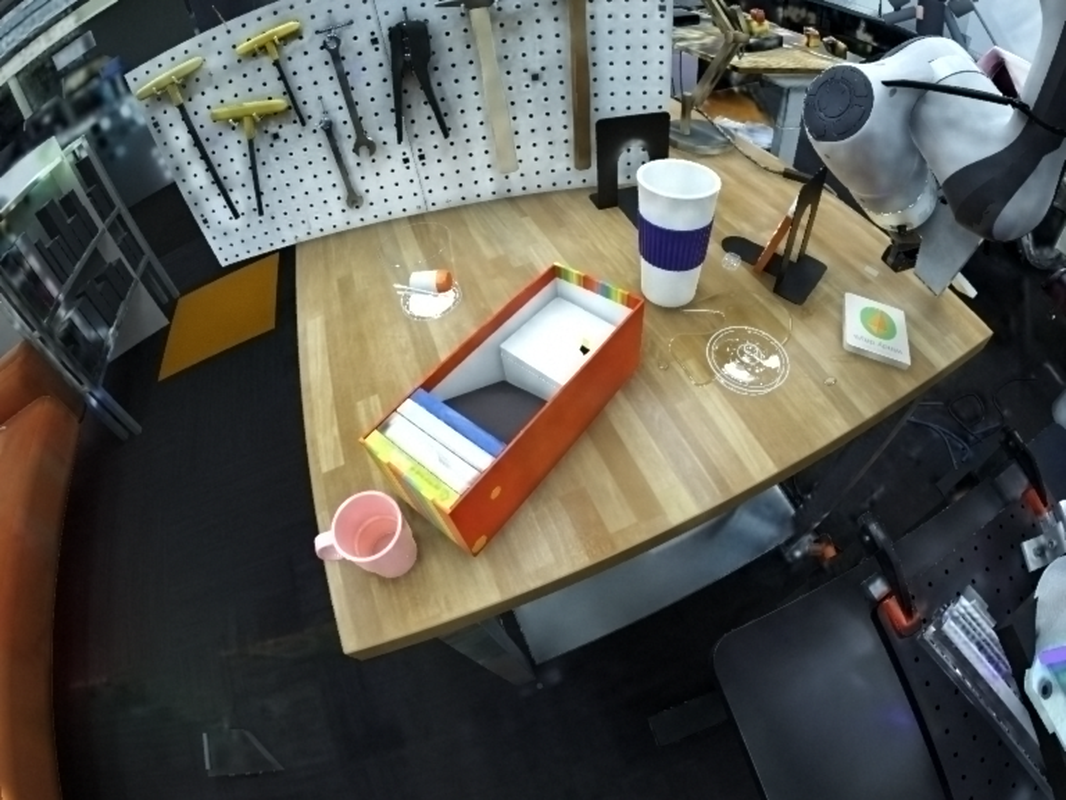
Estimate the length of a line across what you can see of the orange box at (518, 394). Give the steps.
Actual size ≈ 14.0 cm
Opposite edges: (460, 344), (574, 443)
Size in the image = √((574 − 460)² + (443 − 344)²) = 151 px
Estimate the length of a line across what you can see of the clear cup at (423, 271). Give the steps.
Actual size ≈ 8.4 cm
Opposite edges: (391, 286), (455, 257)
Size in the image = √((455 − 391)² + (286 − 257)²) = 70 px
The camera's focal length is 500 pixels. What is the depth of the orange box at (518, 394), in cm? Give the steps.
Depth = focal length × actual size / size in the image = 500 × 14.0 / 151 = 46.4 cm
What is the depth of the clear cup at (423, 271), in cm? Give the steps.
Depth = focal length × actual size / size in the image = 500 × 8.4 / 70 = 60.0 cm
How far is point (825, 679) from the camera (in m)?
0.31
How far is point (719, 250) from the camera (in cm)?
63.8
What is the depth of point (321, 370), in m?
0.57
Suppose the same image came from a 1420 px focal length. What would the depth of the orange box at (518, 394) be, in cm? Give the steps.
Depth = focal length × actual size / size in the image = 1420 × 14.0 / 151 = 131.7 cm
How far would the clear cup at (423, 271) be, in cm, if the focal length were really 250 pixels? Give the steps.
Depth = focal length × actual size / size in the image = 250 × 8.4 / 70 = 30.0 cm
